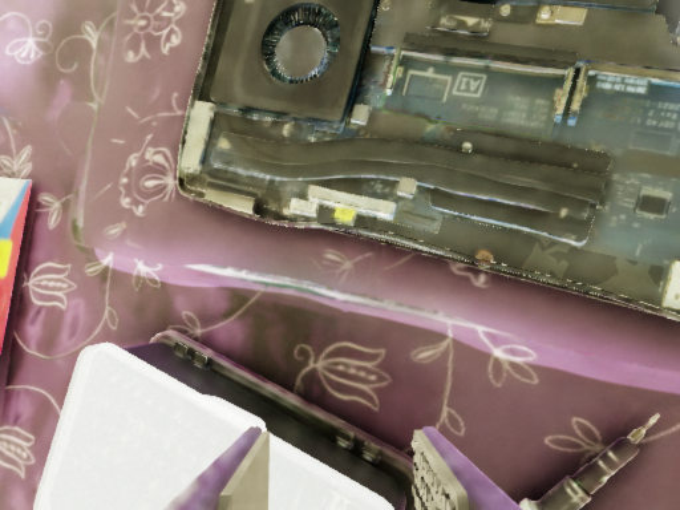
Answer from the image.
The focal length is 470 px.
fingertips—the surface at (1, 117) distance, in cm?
approx. 32.0 cm
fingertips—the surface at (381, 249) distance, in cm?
approx. 11.4 cm
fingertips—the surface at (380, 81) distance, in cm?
approx. 16.3 cm
